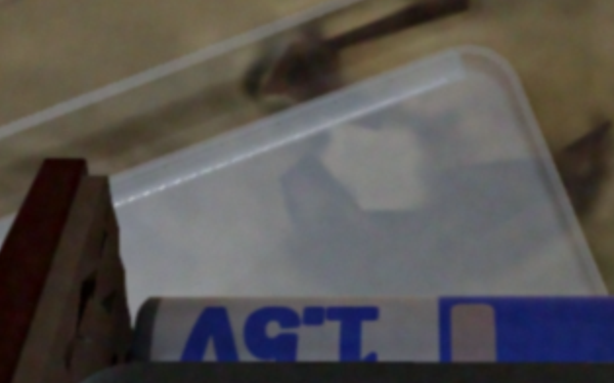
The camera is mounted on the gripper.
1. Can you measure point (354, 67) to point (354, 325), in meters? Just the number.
0.073
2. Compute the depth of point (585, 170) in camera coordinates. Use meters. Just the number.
0.192
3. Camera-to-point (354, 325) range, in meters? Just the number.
0.119
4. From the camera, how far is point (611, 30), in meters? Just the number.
0.182
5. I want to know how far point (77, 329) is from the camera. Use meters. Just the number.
0.109
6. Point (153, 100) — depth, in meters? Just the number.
0.191
